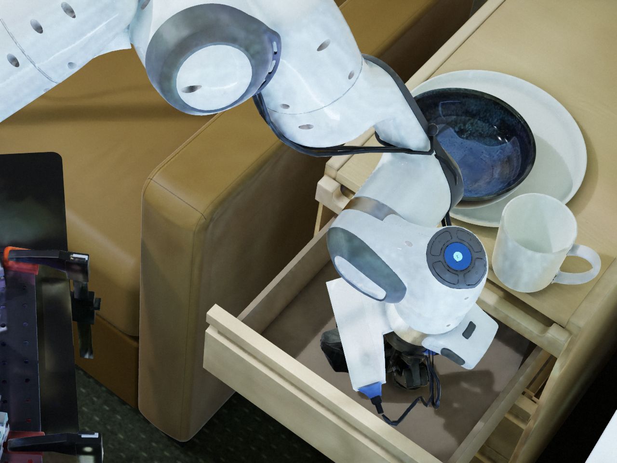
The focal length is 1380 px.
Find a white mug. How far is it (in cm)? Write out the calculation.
Pixel: (547, 228)
Edge pixels: (534, 193), (549, 283)
Span in the image = sqrt((549 - 534)^2 + (283 - 193)^2) = 91 px
Actual span: about 11.4 cm
Depth = focal length * actual span / span in the image = 1380 * 11.4 / 91 = 172.9 cm
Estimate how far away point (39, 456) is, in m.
1.508
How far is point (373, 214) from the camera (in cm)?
150.0
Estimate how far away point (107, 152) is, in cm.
213.0
